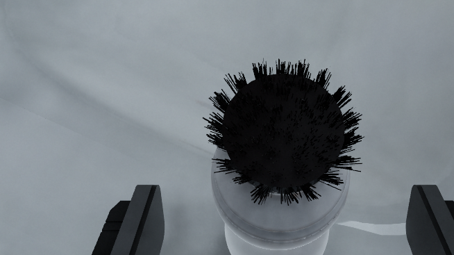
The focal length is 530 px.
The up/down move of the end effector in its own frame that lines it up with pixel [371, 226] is 55 mm down.
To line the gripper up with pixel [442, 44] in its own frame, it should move 107 mm right and 11 mm down.
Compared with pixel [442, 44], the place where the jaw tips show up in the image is lower.
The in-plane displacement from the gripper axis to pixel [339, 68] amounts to 47 mm right and 43 mm down.
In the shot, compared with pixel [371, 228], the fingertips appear higher.
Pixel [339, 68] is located 225 mm from the end effector's fingertips.
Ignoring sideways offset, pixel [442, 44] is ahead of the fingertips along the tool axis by 180 mm.
